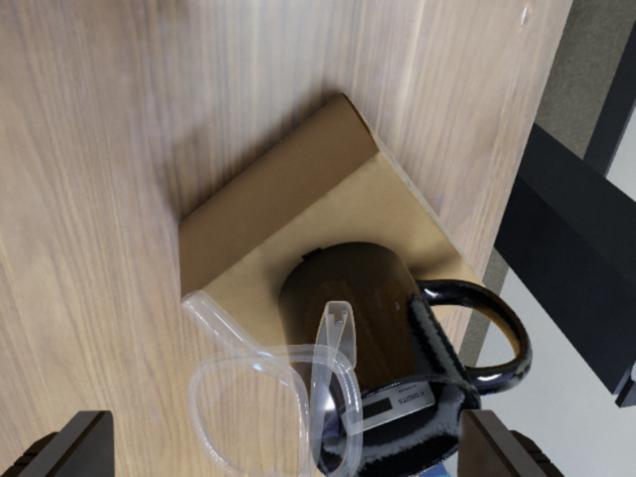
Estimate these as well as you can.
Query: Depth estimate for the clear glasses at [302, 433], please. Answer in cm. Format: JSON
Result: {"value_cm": 15.1}
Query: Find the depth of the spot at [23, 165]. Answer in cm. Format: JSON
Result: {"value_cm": 36.2}
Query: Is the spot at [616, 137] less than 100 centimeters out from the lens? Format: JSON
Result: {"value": false}
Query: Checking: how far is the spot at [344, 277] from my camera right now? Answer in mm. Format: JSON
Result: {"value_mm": 316}
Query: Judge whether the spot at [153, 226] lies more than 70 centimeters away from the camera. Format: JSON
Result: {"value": false}
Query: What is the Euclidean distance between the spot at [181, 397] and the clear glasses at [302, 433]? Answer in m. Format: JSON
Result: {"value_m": 0.403}
